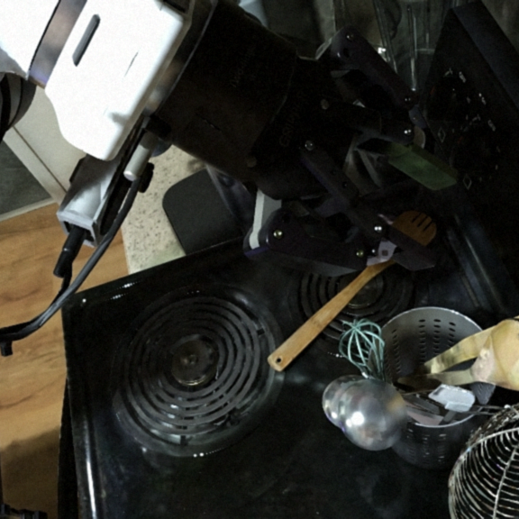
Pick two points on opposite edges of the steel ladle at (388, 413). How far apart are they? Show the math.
Actual size ≈ 5.7 cm
Edge pixels: (367, 449), (400, 394)
Apparent size = √((400 − 367)² + (449 − 394)²) = 64 px
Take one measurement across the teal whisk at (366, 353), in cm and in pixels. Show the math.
Actual size ≈ 3.6 cm
Edge pixels: (346, 357), (383, 350)
Apparent size = √((383 − 346)² + (357 − 350)²) = 38 px
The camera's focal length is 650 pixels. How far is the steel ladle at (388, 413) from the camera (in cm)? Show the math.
Depth = focal length × actual size ÷ apparent size = 650 × 5.7 ÷ 64 = 57.9 cm
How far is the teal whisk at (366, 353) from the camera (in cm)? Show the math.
Depth = focal length × actual size ÷ apparent size = 650 × 3.6 ÷ 38 = 61.6 cm
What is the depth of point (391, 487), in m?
0.74
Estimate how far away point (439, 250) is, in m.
0.88
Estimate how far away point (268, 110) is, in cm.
29.8
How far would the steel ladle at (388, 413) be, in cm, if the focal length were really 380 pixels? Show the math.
Depth = focal length × actual size ÷ apparent size = 380 × 5.7 ÷ 64 = 33.8 cm
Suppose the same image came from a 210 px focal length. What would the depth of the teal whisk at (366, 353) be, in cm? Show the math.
Depth = focal length × actual size ÷ apparent size = 210 × 3.6 ÷ 38 = 19.9 cm
